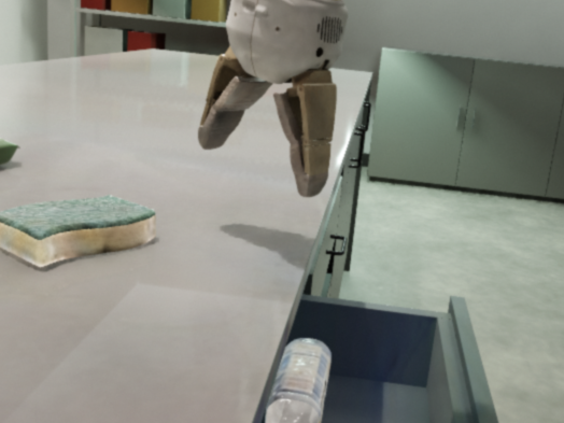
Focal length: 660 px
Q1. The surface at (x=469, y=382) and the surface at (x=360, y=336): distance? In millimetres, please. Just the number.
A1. 212

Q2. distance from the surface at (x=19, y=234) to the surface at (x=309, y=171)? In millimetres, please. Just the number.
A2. 221

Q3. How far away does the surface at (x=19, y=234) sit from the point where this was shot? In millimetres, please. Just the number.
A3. 503

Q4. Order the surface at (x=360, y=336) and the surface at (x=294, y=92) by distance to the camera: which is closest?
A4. surface at (x=294, y=92)

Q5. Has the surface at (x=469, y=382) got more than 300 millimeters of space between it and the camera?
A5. yes

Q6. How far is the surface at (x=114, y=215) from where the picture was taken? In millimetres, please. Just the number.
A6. 551

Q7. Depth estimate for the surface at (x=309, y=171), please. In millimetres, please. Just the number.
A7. 528

